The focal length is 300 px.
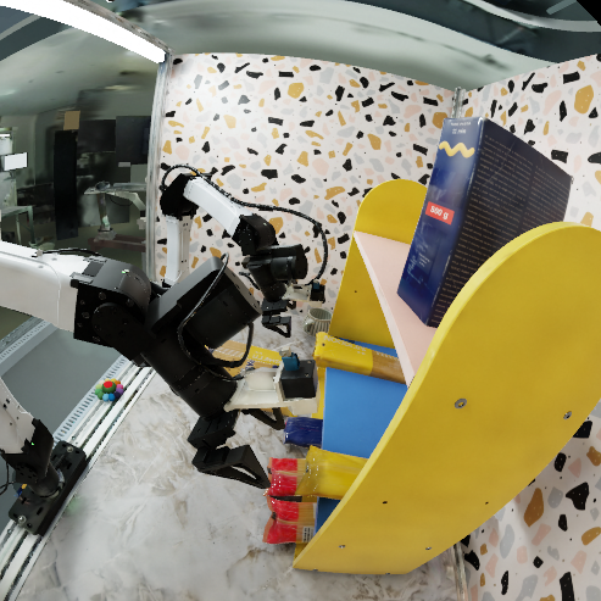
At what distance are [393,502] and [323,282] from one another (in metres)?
0.931

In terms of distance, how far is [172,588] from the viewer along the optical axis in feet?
0.867

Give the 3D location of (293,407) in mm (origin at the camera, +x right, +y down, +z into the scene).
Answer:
(-6, 102, 274)

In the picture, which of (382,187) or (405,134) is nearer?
(382,187)

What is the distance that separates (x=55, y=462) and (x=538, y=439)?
0.694 meters

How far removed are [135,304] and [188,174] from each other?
517mm

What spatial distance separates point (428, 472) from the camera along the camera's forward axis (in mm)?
206

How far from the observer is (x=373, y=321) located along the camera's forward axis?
706mm

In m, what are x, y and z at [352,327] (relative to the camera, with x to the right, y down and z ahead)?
(0.127, 0.064, 0.718)

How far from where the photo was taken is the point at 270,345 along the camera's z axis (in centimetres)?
89.6

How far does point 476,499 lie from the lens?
0.225 meters

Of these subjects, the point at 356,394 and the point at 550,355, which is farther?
the point at 356,394

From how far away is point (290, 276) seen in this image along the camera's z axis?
595mm

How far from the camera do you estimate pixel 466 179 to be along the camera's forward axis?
206 mm

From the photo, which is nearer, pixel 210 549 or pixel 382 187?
pixel 210 549

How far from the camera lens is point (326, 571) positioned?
1.111 feet

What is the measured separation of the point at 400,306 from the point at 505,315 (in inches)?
5.42

